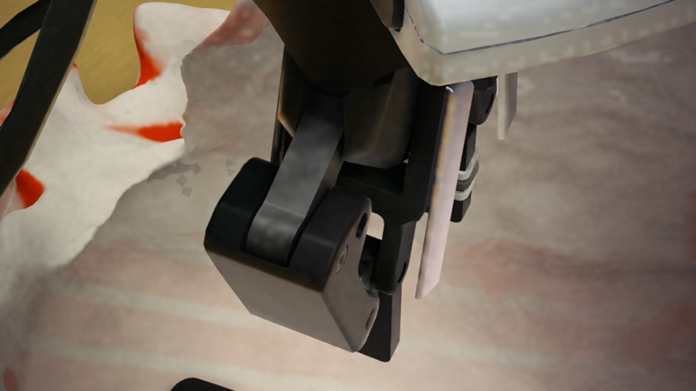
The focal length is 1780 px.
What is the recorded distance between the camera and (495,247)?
0.627 meters

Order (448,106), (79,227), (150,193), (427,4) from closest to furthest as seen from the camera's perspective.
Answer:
(427,4) < (448,106) < (79,227) < (150,193)

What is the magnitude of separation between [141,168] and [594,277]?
16.4cm

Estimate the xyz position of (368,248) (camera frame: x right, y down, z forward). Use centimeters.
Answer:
(0.5, 1.2, 40.8)

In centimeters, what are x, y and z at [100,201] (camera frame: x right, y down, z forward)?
(-7.9, 0.2, 57.0)

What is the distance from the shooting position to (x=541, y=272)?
62.8 cm

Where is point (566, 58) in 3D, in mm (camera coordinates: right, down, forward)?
(32, -20, 264)

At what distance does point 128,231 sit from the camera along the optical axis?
2.059ft

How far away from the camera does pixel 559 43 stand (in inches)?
10.22

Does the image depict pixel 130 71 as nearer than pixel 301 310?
No

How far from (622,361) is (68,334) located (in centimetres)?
19.0

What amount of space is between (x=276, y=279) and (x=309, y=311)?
2.0 centimetres

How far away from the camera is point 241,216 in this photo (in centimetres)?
35.2

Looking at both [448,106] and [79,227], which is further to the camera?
[79,227]

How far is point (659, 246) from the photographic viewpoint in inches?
24.28

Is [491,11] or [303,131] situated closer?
[491,11]

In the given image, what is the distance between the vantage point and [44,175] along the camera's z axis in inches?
22.88

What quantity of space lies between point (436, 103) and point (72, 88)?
0.905 ft

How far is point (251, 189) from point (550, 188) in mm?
259

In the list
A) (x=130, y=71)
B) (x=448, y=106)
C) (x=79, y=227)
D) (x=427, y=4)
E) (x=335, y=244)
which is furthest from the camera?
(x=130, y=71)

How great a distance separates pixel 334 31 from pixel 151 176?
28.3cm

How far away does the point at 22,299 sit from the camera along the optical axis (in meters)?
0.509

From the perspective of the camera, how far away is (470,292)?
0.624 metres
